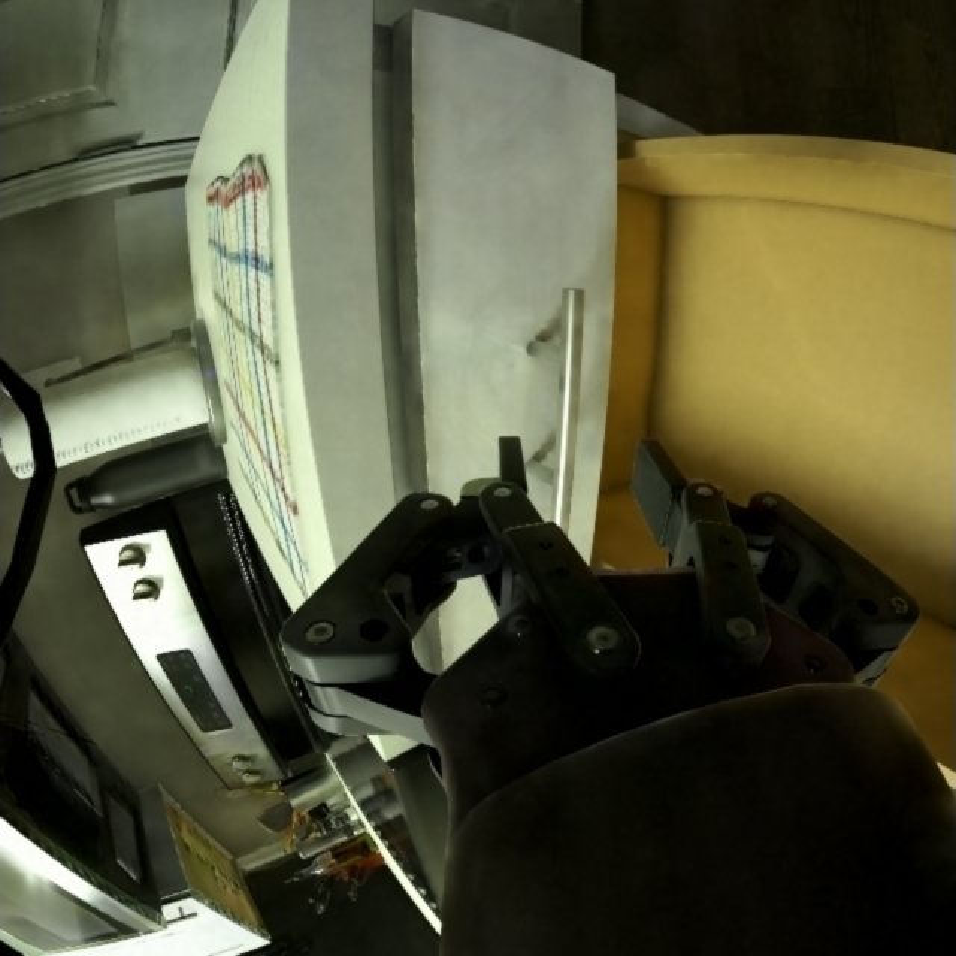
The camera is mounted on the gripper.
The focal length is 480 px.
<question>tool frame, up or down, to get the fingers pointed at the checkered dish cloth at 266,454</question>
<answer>down</answer>
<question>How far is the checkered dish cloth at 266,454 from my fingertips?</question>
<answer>20.9cm</answer>
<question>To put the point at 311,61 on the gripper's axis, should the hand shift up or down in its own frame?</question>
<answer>up</answer>
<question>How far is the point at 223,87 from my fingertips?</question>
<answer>34.7cm</answer>
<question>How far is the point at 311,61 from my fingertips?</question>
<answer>19.0cm</answer>
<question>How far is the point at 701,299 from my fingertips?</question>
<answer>40.3cm</answer>
